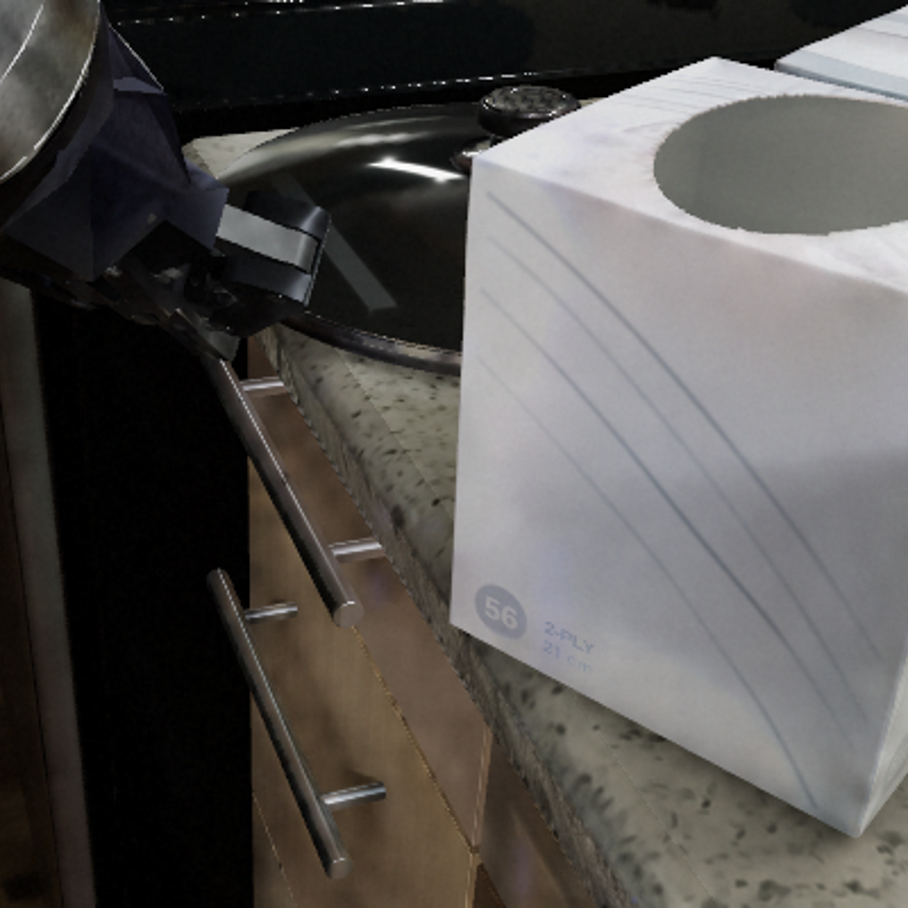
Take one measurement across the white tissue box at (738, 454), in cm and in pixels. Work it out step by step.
Real span ≈ 16.0 cm
Opposite edges: (671, 739), (826, 84)
Span in the image = √((826 - 671)² + (739 - 84)²) = 673 px
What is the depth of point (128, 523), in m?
0.782
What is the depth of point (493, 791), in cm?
49.3
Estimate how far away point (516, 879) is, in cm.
48.5
